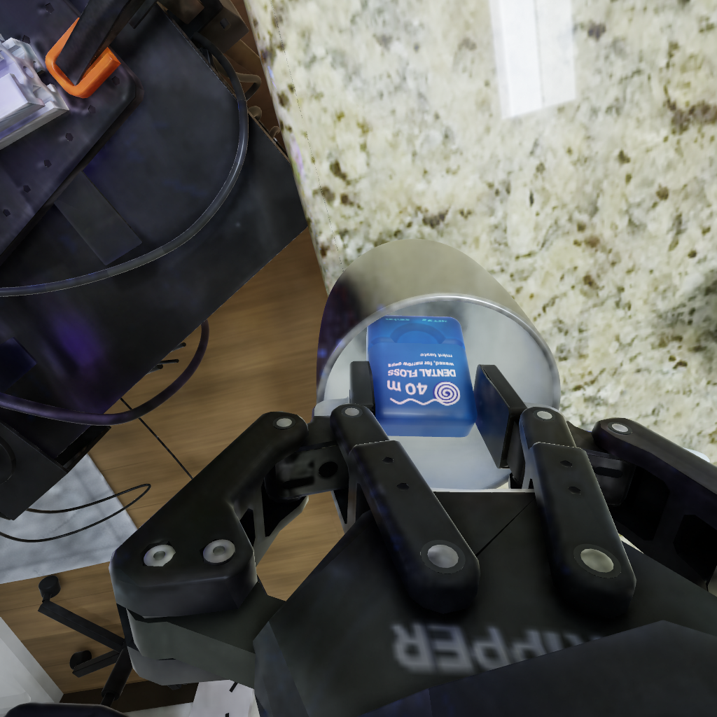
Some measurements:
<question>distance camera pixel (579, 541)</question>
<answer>77 mm</answer>
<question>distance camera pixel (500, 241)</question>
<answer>233 mm</answer>
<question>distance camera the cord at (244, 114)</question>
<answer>301 mm</answer>
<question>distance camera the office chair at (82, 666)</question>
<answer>1534 mm</answer>
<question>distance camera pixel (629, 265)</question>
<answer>237 mm</answer>
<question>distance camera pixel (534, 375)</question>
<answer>164 mm</answer>
